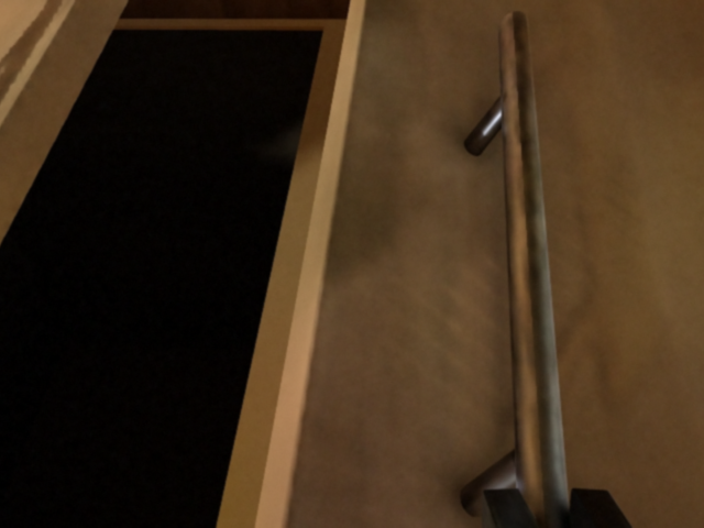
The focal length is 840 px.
<question>How far away does the spot at pixel (x=548, y=437) sit from the point where this was shot?</question>
<answer>I'd say 17.3 cm.</answer>
<question>what's the real distance the spot at pixel (x=486, y=331) to the spot at pixel (x=417, y=344)</question>
<answer>It comes to 2.5 cm.</answer>
<question>Depth reading at the spot at pixel (x=417, y=344)?</question>
<answer>Maybe 21.7 cm.</answer>
<question>Depth to the spot at pixel (x=562, y=394), please.</question>
<answer>Looks like 23.0 cm.</answer>
<question>Checking: how far is the spot at pixel (x=138, y=464) from my camera right now?</question>
<answer>93.2 cm or so.</answer>
<question>The spot at pixel (x=486, y=331): more than 50 cm from the lens or not? (yes/no)</question>
<answer>No</answer>
<question>Tell me the distance between the spot at pixel (x=646, y=197) and the spot at pixel (x=138, y=464).</question>
<answer>Just about 75.1 cm.</answer>
